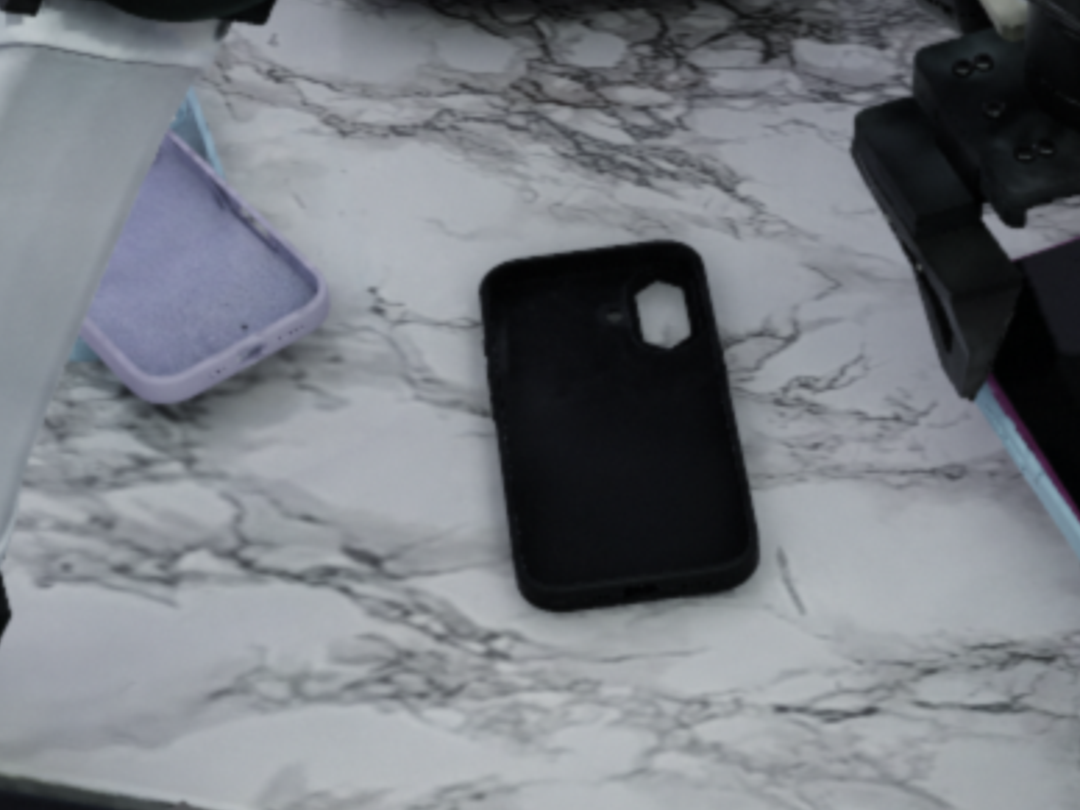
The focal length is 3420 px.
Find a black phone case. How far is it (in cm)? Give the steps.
Pixel: (583, 521)
Opposite edges: (498, 442), (734, 409)
Size in pixels = sqrt((734 - 498)**2 + (442 - 409)**2) = 238 px
True size ~ 7.6 cm
Depth = focal length * true size / size in pixels = 3420 * 7.6 / 238 = 109.2 cm
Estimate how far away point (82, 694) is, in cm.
105.0
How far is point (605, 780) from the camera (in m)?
1.004
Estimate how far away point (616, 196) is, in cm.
119.7
